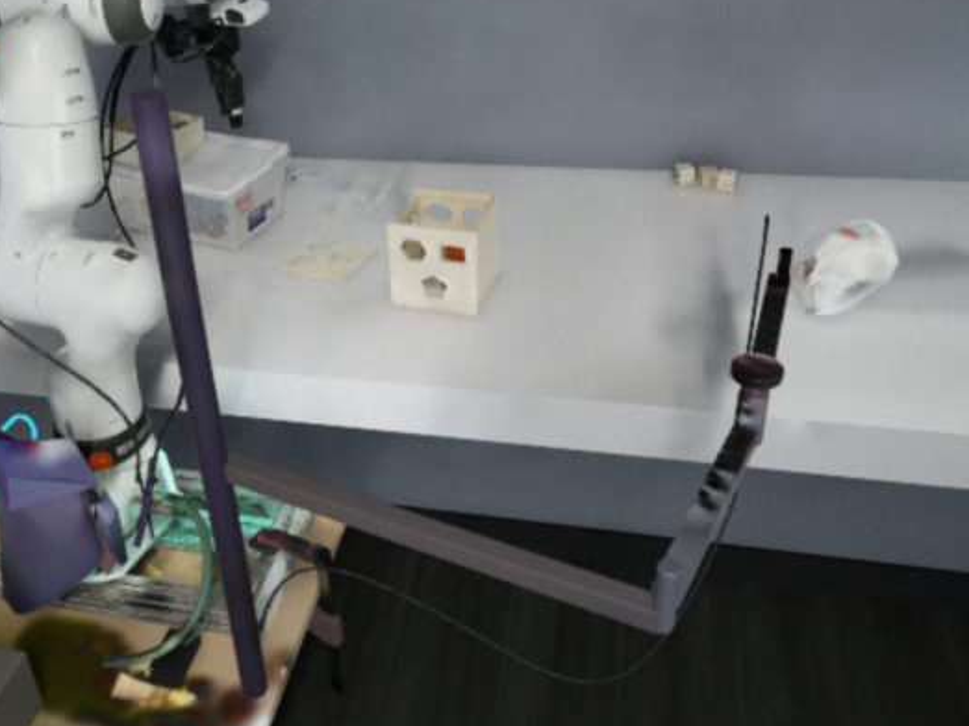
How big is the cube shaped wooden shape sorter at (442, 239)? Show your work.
Real size ≈ 20.0 cm
Edges: (442, 188), (442, 310)
Size in pixels = 310 - 188 = 122 px
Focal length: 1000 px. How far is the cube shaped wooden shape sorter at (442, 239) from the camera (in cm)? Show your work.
Distance from the camera = focal length * real size / size in pixels = 1000 * 20.0 / 122 = 163.9 cm
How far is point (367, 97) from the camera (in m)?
1.995
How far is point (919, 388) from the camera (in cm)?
131.4
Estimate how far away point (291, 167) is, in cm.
206.4
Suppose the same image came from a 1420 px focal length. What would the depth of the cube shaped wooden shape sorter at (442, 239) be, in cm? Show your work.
Distance from the camera = focal length * real size / size in pixels = 1420 * 20.0 / 122 = 232.8 cm
